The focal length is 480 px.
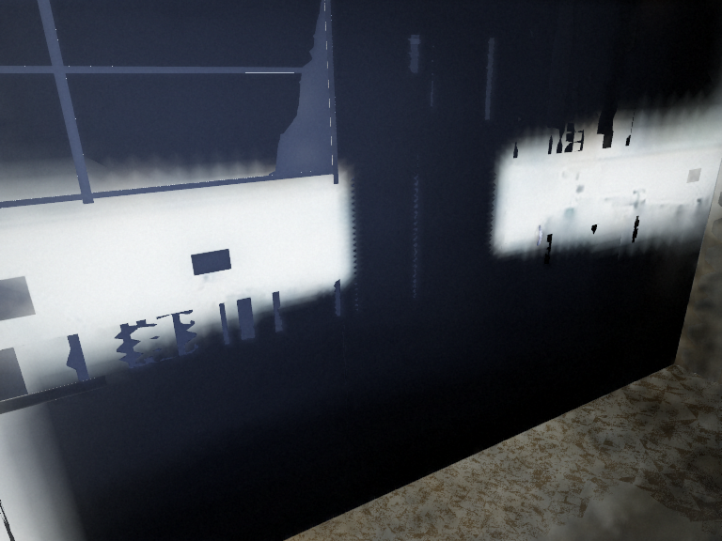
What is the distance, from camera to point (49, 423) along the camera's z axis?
137.8 cm

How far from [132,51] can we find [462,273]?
1388 millimetres

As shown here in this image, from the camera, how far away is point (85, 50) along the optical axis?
3.816 ft

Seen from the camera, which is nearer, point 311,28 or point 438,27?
point 311,28

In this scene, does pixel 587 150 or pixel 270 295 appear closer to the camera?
pixel 270 295

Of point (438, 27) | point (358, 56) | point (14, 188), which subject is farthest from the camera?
point (438, 27)

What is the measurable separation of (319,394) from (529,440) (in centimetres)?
128.9

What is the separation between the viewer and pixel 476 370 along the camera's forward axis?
220.1 centimetres

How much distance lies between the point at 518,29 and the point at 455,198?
65.3 cm

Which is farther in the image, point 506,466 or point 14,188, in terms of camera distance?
point 506,466

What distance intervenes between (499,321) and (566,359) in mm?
613

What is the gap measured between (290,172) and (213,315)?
0.52 meters

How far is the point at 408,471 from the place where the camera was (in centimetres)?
218.4

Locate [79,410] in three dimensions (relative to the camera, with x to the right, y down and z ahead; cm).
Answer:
(-83.4, 41.6, 140.8)

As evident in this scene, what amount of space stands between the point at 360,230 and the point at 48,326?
0.98 m

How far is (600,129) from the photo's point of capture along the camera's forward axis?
6.954ft

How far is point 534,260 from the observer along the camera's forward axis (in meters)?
2.17

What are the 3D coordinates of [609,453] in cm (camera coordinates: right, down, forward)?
(123.7, 91.0, 236.6)

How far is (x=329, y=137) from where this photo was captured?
1528 mm

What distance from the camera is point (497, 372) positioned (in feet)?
7.48

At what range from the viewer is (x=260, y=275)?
155.5 cm

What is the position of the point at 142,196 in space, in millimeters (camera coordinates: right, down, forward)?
(-607, -205, 1319)

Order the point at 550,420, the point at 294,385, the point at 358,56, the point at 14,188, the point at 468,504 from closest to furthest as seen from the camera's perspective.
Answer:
the point at 14,188, the point at 358,56, the point at 294,385, the point at 468,504, the point at 550,420
